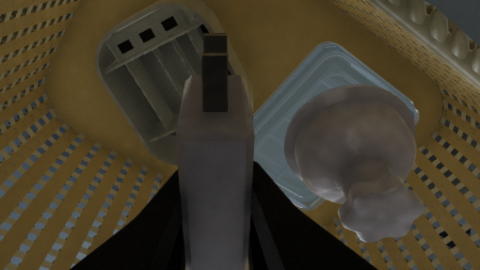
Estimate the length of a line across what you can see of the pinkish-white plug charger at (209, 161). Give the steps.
Real size ≈ 1.8 cm
Edges: (177, 161), (252, 161)
Apparent size = 252 − 177 = 75 px
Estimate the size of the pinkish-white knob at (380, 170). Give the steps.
Real size ≈ 5.3 cm
Edges: (312, 97), (420, 214)
Apparent size = √((420 − 312)² + (214 − 97)²) = 159 px
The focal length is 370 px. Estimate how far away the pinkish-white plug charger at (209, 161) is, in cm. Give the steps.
Depth = focal length × real size / apparent size = 370 × 1.8 / 75 = 8.9 cm
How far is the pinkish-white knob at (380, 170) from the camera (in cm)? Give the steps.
Depth = focal length × real size / apparent size = 370 × 5.3 / 159 = 12.3 cm
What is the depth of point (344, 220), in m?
0.12
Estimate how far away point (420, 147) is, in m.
0.18
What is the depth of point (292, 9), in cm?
14.4
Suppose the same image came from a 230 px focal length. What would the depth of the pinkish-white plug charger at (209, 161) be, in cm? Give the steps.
Depth = focal length × real size / apparent size = 230 × 1.8 / 75 = 5.5 cm
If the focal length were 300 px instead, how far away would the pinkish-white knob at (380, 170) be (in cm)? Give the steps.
Depth = focal length × real size / apparent size = 300 × 5.3 / 159 = 10.0 cm
